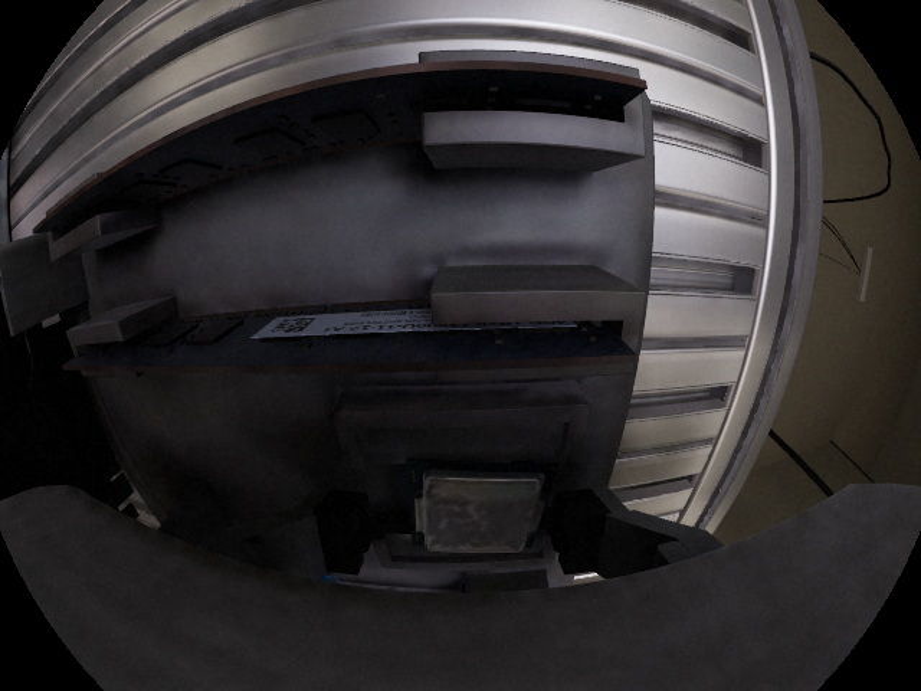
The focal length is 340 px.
In its own frame, the gripper should go toward the spot at pixel column 510, row 570 by 1.9 centimeters right and 4.4 centimeters down.
In its own frame, the gripper should go toward the spot at pixel column 186, row 449 by 10.1 centimeters left and 0.8 centimeters up.
With respect to the fingers, the spot at pixel column 704, row 470 is located on the right.
From the viewpoint of this photo, the spot at pixel column 186, row 449 is 9.4 centimeters away.
Along the gripper's pointing direction, the spot at pixel column 510, row 570 lies ahead of the fingertips by 2.6 centimeters.
Looking down the gripper's axis, the fingertips are behind the spot at pixel column 704, row 470 by 2.1 centimeters.
